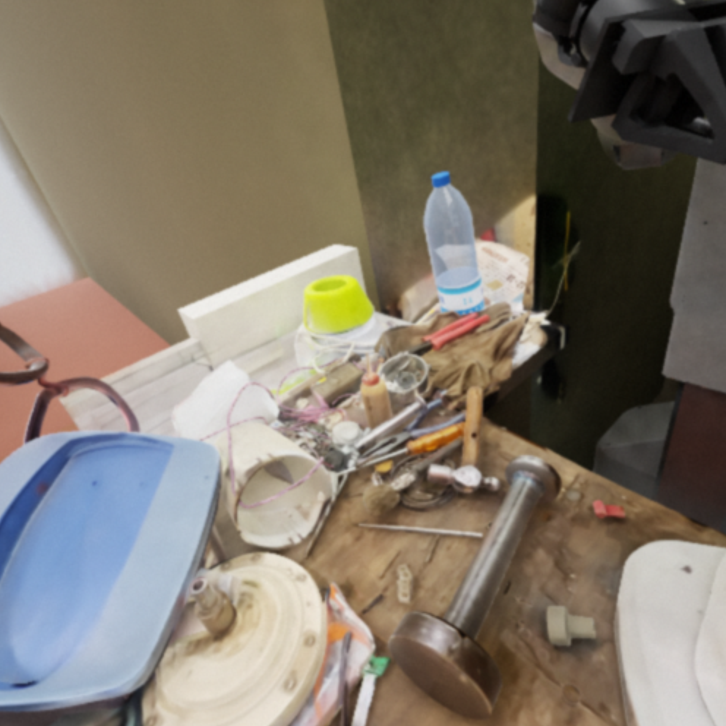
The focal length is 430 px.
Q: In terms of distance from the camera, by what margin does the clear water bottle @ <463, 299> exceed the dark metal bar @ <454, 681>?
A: My estimate is 0.491 m.
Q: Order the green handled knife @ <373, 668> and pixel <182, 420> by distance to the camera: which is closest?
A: I'd say the green handled knife @ <373, 668>.
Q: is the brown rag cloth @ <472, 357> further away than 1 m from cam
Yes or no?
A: No
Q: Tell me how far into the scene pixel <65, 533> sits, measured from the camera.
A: 0.399 m from the camera.
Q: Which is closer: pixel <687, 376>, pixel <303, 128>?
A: Pixel <687, 376>.
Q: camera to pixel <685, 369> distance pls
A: Roughly 0.659 m.
